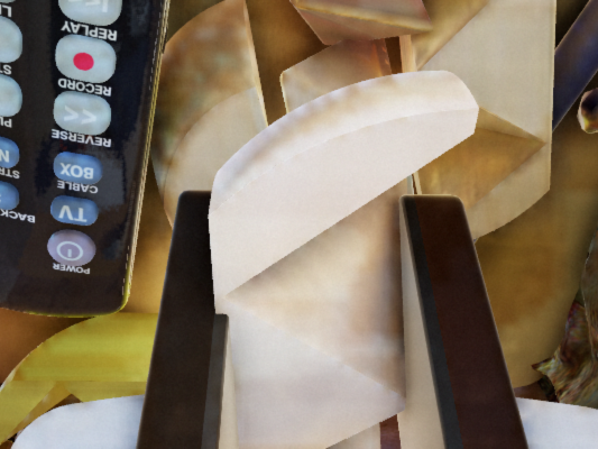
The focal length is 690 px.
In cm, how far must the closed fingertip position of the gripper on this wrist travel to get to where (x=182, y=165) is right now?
4.5

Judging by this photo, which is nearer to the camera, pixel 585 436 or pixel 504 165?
pixel 585 436

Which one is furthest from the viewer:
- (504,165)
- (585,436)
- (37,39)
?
(504,165)

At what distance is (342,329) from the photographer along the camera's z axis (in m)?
0.074

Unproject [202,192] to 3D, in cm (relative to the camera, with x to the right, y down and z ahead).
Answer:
(-1.1, -0.4, 8.0)

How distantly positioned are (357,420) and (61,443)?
34mm

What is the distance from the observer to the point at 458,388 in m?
0.062

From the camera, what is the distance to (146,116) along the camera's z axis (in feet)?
0.378

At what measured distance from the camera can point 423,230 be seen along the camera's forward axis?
0.251 ft

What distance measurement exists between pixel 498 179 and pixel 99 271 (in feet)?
0.256

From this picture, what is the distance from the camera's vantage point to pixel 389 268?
80 millimetres

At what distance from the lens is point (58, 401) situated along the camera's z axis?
0.174m

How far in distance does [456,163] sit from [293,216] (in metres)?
0.081

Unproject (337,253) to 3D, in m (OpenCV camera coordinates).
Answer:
(0.004, 0.003, 0.076)

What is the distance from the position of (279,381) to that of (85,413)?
21 millimetres

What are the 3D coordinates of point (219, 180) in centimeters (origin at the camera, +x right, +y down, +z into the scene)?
(-0.7, -0.4, 6.4)

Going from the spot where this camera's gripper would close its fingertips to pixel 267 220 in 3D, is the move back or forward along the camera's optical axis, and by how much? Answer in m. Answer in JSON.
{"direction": "back", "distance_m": 0.028}

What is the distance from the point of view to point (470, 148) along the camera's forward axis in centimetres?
13.4

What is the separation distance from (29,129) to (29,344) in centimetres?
8.1

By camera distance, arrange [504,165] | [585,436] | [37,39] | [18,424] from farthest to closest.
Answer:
1. [18,424]
2. [504,165]
3. [37,39]
4. [585,436]

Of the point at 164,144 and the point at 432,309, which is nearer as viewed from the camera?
the point at 432,309

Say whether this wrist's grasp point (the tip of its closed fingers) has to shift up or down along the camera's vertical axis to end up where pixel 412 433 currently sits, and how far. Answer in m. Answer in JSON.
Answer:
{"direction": "down", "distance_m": 0.019}

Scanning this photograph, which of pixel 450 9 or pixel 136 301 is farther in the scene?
pixel 136 301

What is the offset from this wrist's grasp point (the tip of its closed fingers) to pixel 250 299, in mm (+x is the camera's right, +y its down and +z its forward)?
(-7, 4, -21)

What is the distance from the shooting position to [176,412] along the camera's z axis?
6.0 cm

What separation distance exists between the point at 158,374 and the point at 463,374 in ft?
0.091

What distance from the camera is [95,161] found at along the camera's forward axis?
0.387 ft
